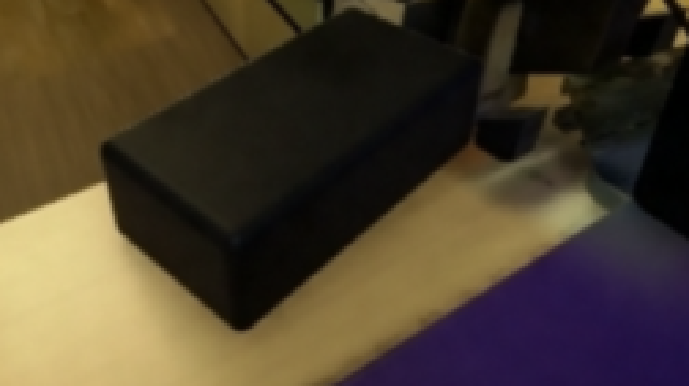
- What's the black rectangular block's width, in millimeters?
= 83
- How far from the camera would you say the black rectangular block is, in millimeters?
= 254
